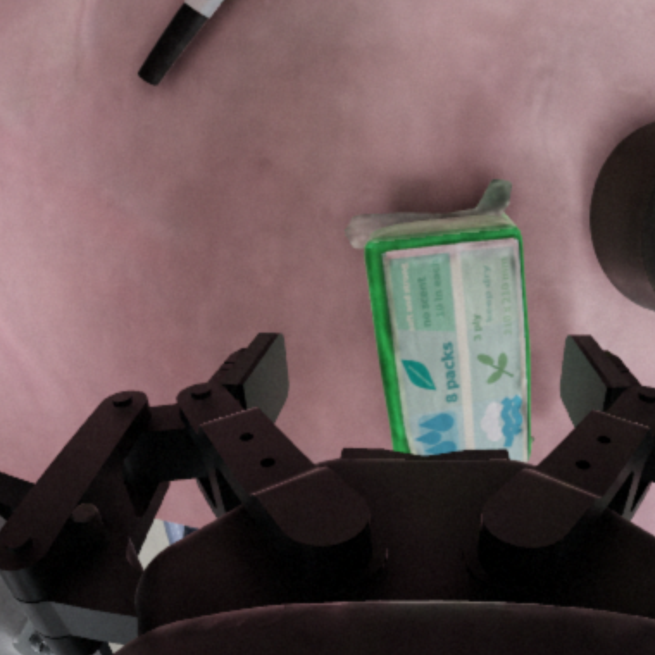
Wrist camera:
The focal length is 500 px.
From the viewpoint, the surface at [257, 366] is farther than the surface at [73, 512] by approximately 0.055 m.
From where the picture was taken, the surface at [493, 380] is about 0.201 m away.
In this image, the depth of the surface at [595, 521] is roughly 0.063 m.
